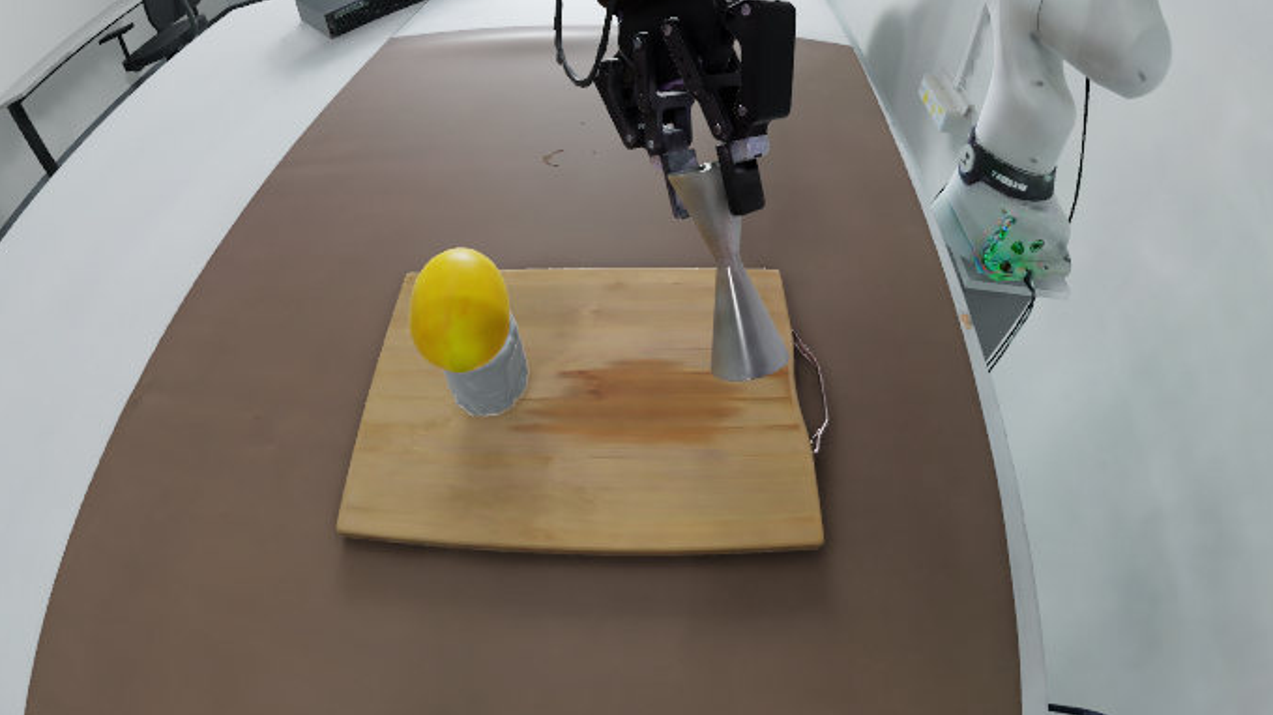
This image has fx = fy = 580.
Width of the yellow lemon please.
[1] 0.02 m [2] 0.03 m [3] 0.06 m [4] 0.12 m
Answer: 3
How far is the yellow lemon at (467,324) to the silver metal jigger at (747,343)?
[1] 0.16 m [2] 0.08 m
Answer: 1
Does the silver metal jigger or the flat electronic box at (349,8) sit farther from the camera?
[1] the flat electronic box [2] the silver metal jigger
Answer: 1
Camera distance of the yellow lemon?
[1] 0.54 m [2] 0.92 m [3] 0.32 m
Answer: 3
